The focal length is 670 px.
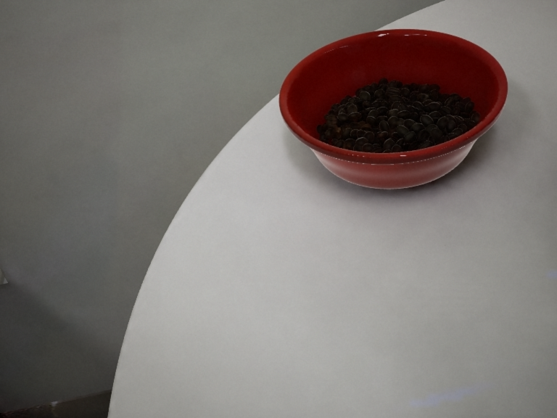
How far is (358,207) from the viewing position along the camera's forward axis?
0.485m

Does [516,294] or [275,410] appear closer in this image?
[275,410]

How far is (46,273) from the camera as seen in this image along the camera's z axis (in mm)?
978

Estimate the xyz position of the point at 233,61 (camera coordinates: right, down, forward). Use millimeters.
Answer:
(-54, -175, 795)

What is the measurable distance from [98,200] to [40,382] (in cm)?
42.6

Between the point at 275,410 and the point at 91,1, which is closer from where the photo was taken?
the point at 275,410

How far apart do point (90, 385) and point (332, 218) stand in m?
0.841

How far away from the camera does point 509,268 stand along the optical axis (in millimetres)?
424

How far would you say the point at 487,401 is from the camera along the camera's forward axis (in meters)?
0.361

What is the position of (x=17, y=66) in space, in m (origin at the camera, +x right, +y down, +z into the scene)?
(-0.295, -0.161, 0.758)

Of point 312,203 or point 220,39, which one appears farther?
point 220,39

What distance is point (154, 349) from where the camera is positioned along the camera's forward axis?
419 mm

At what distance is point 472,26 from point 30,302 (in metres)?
0.744

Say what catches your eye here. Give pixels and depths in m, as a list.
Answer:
- red bowl (302, 105): 0.522 m

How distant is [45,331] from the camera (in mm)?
1061

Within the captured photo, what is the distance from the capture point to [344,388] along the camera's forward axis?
1.245 ft

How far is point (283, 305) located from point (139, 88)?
1.500 feet

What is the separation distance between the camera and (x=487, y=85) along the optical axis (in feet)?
1.618
